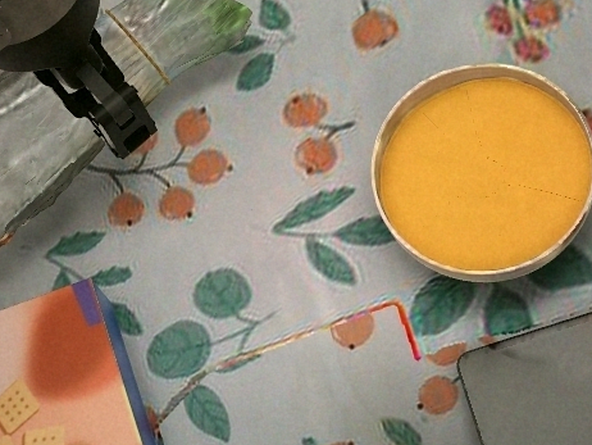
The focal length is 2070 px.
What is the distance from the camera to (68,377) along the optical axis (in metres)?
1.089

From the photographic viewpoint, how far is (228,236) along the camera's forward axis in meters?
1.152

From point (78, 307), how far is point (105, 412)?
0.199 feet

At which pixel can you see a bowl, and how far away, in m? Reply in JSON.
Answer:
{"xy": [379, 153], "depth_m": 1.099}

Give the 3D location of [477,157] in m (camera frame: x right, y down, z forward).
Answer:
(0.097, -0.035, 1.101)

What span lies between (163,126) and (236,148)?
1.79 inches

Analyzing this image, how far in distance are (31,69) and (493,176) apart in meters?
0.252

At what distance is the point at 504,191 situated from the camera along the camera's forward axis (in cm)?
109.1

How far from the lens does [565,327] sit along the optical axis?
3.581 ft

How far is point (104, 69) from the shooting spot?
108.6 cm

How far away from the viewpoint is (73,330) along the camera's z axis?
1.098 meters

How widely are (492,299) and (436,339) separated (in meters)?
0.037

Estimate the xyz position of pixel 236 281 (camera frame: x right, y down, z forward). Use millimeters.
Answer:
(-33, 33, 1142)

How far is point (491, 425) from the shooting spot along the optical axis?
108.0 cm

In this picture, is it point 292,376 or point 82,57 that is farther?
point 292,376

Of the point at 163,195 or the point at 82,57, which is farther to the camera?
the point at 163,195

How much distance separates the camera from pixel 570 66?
45.41 inches
